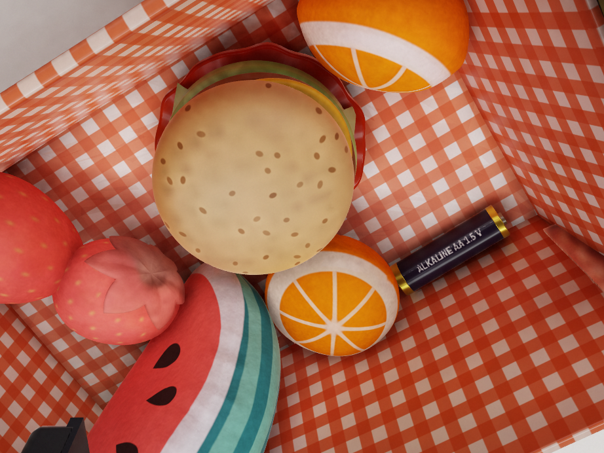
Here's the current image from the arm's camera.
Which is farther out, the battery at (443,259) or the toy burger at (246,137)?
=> the battery
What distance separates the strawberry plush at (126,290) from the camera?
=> about 246 millimeters
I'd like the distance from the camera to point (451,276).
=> about 283 millimeters
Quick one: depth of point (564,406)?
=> about 222 millimeters
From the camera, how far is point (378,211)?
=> about 282 millimeters
